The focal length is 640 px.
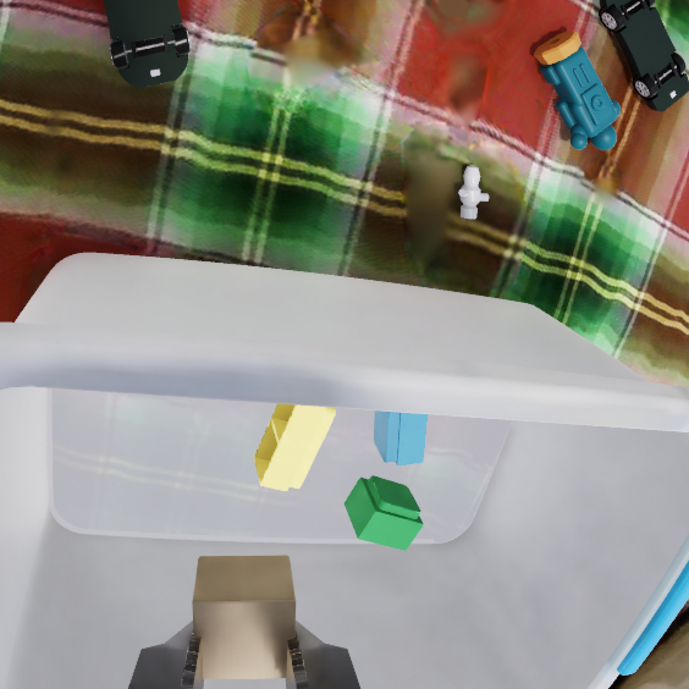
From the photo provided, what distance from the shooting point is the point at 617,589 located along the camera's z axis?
234 millimetres

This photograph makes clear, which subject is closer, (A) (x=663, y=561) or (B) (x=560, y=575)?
(A) (x=663, y=561)

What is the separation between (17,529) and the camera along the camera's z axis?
0.669ft

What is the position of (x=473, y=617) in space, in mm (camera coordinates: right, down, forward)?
(68, 135, 298)

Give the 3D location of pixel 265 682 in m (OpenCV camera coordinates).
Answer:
(-0.029, 0.139, 0.236)

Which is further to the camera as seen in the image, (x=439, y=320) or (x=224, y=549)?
(x=224, y=549)

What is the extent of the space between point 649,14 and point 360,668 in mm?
317

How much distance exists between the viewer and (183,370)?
0.128 meters

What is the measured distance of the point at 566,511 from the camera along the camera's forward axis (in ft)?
0.896

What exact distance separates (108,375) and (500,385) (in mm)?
90

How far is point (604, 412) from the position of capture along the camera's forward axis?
162 mm

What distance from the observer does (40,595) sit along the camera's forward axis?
0.773ft

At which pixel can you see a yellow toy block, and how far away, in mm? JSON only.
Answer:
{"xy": [282, 450], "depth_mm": 268}

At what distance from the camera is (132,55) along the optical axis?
20.0 centimetres

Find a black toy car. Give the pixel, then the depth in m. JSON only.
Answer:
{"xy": [661, 73], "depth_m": 0.255}

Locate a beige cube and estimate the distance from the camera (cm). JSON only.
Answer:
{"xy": [248, 596], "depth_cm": 14.8}

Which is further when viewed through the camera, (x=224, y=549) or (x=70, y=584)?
(x=224, y=549)

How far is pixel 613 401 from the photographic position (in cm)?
16.2

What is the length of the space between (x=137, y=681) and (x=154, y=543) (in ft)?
0.617

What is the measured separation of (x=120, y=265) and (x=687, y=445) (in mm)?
218
